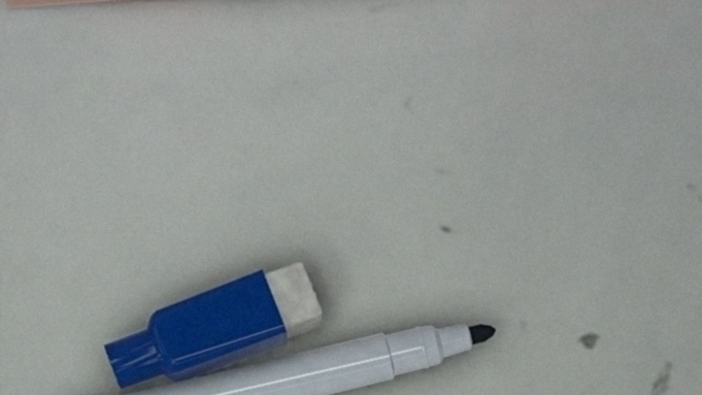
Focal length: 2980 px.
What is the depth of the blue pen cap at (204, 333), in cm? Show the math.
True size ≈ 4.1 cm
Opposite edges: (112, 369), (314, 291)
Size in pixels = √((314 - 112)² + (369 - 291)²) = 217 px
Depth = focal length × true size / size in pixels = 2980 × 4.1 / 217 = 56.3 cm
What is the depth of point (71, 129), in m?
0.59
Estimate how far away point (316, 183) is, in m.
0.58
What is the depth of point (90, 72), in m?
0.59
